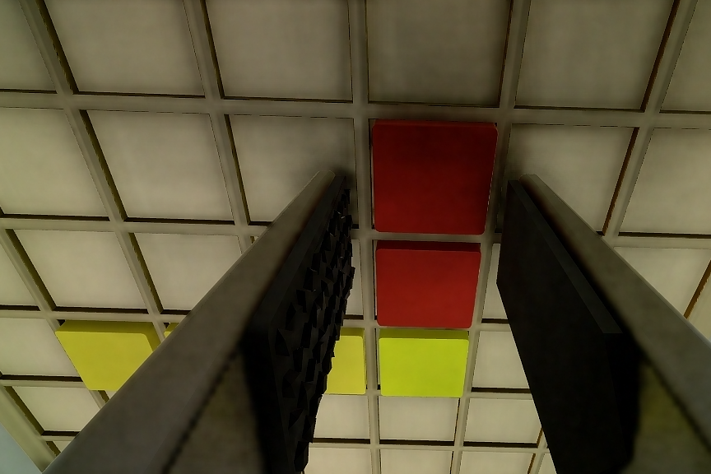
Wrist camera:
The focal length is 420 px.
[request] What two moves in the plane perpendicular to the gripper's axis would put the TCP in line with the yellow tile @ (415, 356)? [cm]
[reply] Left: 0.2 centimetres and down: 4.5 centimetres.
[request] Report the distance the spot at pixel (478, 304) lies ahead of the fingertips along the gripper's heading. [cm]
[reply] 1.3 centimetres.
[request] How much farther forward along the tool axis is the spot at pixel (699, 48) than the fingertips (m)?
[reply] 0.007 metres.
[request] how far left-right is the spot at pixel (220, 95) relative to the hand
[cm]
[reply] Left: 4.1 centimetres.
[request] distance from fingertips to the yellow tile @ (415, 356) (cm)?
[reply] 4.6 centimetres.
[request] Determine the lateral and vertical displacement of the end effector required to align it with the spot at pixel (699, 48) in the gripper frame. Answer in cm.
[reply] Right: 5.2 centimetres and up: 3.6 centimetres.
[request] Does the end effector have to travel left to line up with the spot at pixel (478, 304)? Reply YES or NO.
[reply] NO.
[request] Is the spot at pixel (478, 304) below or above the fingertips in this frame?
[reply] Below.
